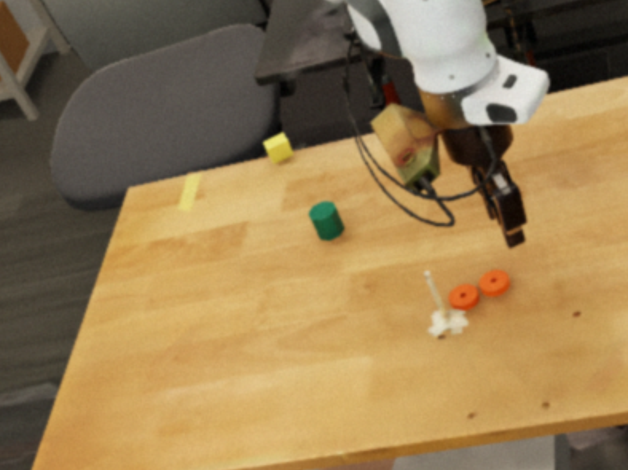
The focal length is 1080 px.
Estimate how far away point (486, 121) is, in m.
1.100
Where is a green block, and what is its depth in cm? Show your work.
Location: (329, 217)
Edge pixels: (318, 203), (334, 238)
Apparent size = √((334 − 318)² + (238 − 203)²) = 38 px
True size ≈ 5.2 cm
Depth = focal length × true size / apparent size = 1080 × 5.2 / 38 = 147.8 cm
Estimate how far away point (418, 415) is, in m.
1.201
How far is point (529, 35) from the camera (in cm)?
274.0
